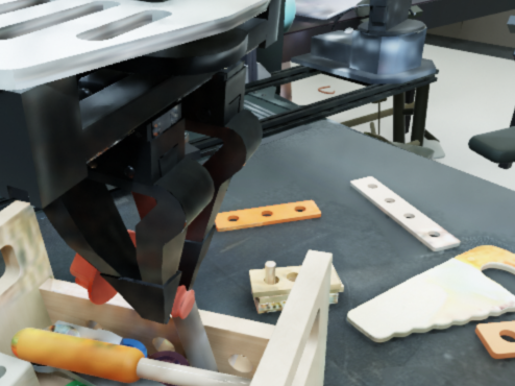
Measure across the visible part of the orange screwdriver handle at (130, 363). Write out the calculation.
True size ~ 1.9 cm
Edge pixels: (127, 382), (134, 347)
Apparent size = sqrt((134 - 127)**2 + (382 - 347)**2) = 36 px
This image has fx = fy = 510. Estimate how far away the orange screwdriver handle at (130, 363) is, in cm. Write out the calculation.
Depth = focal length * true size / apparent size = 510 * 1.9 / 36 = 26.9 cm
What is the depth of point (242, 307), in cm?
41.9
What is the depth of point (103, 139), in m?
0.111
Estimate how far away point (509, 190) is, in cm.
54.5
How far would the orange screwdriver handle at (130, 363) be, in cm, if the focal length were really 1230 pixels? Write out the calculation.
Depth = focal length * true size / apparent size = 1230 * 1.9 / 36 = 64.9 cm
